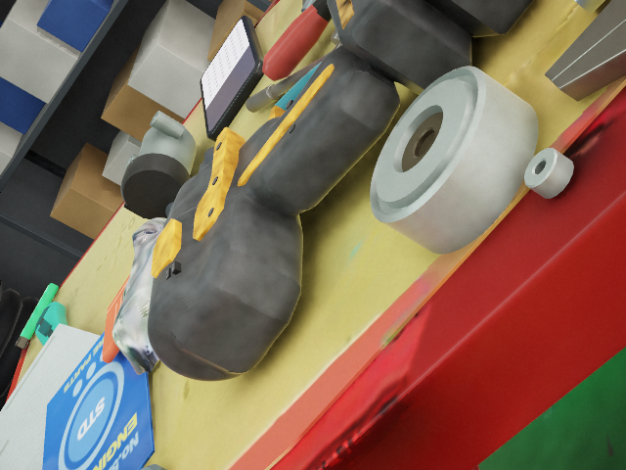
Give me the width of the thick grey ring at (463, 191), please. roughly 75 millimetres
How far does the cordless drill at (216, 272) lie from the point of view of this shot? roughly 498 millimetres
